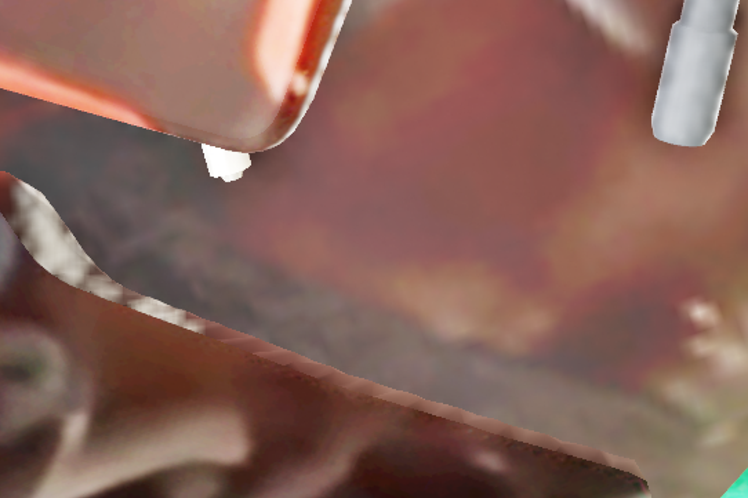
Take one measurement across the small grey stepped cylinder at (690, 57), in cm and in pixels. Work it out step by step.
Actual span ≈ 1.2 cm
Endpoints: (666, 52), (730, 66)
Span in pixels = √((730 − 666)² + (66 − 52)²) = 66 px
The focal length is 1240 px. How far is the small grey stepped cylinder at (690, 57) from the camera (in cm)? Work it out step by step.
Distance from the camera = focal length × actual span ÷ span in pixels = 1240 × 1.2 ÷ 66 = 22.5 cm
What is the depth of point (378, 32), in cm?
25.8
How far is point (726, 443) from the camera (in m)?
0.28
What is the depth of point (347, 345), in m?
0.29
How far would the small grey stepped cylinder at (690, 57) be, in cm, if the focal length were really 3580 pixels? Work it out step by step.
Distance from the camera = focal length × actual span ÷ span in pixels = 3580 × 1.2 ÷ 66 = 65.1 cm
